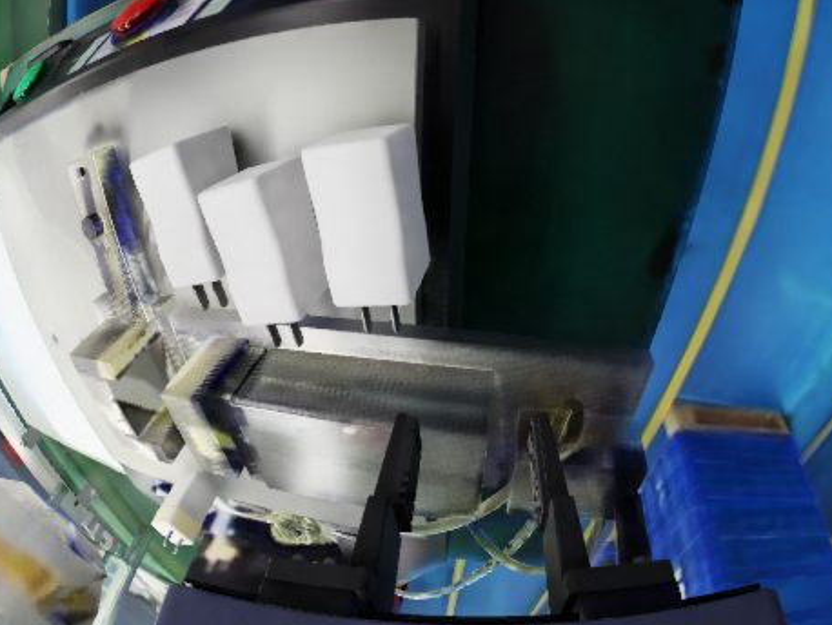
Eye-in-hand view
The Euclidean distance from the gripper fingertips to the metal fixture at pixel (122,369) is 7.9 inches.
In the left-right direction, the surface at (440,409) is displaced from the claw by 0.6 inches to the left.
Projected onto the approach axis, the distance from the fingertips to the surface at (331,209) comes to 1.5 inches.
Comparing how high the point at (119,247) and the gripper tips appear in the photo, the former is higher.
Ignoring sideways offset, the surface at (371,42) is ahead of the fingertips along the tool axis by 3.0 inches.
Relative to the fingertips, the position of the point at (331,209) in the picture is higher.
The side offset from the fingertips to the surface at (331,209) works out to 1.9 inches to the left.
